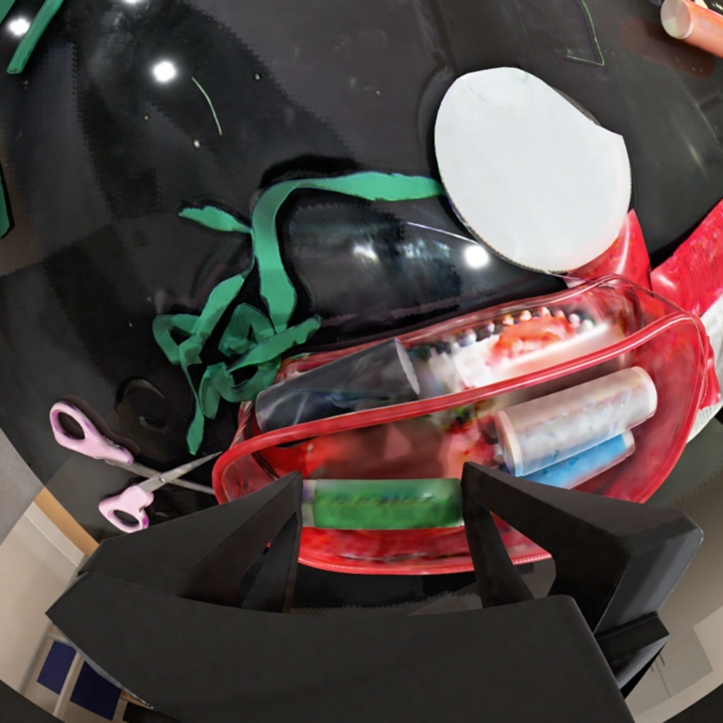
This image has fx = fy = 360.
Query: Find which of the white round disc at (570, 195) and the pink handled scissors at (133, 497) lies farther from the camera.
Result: The pink handled scissors
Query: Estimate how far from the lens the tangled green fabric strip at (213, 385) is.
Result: 12 cm
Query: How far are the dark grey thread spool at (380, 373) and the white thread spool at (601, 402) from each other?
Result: 7 cm
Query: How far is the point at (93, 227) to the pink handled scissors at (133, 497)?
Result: 12 cm
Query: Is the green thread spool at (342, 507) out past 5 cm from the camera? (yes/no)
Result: Yes
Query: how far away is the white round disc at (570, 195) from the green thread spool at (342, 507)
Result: 12 cm
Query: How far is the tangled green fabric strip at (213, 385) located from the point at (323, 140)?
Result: 9 cm
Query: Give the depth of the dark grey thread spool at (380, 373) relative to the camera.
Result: 9 cm
